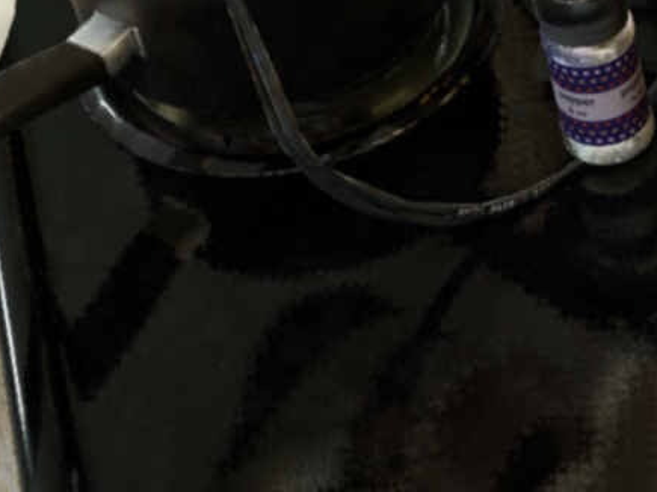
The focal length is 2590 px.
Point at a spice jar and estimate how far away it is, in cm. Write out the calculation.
Position in the image: (604, 112)
Opposite edges: (555, 101), (644, 82)
Apparent span = √((644 − 555)² + (101 − 82)²) = 91 px
Actual span ≈ 4.3 cm
Depth = focal length × actual span ÷ apparent span = 2590 × 4.3 ÷ 91 = 122.4 cm
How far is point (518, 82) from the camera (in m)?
1.306
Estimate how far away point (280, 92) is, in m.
1.128
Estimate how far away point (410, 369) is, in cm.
118.0
